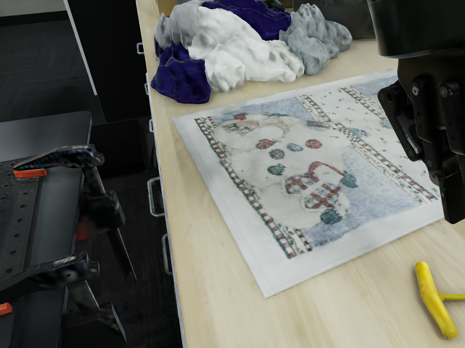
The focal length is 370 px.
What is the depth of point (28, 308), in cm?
34.3
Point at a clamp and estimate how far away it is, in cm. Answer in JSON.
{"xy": [95, 215], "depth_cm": 54.1}
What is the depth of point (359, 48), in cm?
81.3
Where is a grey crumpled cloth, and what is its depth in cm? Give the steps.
Location: (326, 38)
Endpoints: (294, 11), (331, 59)
Apparent span = sqrt((331 - 294)^2 + (59 - 11)^2) = 61 px
True span: about 11.9 cm
Depth = focal length * true span / apparent span = 370 * 11.9 / 61 = 72.2 cm
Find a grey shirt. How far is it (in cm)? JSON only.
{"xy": [184, 33], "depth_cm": 66.6}
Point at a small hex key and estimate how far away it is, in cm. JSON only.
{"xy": [435, 297], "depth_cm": 30.2}
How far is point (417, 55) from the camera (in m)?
0.194
